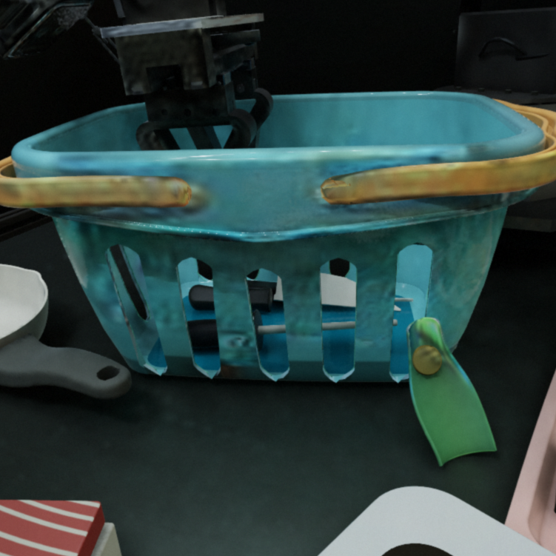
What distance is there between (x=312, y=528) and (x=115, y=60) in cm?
57.1

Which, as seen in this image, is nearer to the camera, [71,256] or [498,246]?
[71,256]

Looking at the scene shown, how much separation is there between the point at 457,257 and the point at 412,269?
5.68 inches

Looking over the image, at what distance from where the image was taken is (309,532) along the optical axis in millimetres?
206

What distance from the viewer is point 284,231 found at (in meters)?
0.213

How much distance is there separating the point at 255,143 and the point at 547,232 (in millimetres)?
225

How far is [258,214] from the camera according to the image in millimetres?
211

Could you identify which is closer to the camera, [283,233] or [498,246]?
[283,233]

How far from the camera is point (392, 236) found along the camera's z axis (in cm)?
22.6

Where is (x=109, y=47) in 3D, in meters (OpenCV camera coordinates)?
(-0.196, -0.268, 0.638)

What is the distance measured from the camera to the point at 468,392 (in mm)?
244

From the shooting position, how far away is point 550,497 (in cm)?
21.2

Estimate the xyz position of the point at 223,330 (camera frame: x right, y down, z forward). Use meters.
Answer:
(-0.026, 0.025, 0.264)

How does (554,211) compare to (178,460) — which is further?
(554,211)

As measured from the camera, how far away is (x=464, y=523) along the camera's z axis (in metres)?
0.167

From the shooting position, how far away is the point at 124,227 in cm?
22.1

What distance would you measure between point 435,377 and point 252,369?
90 millimetres
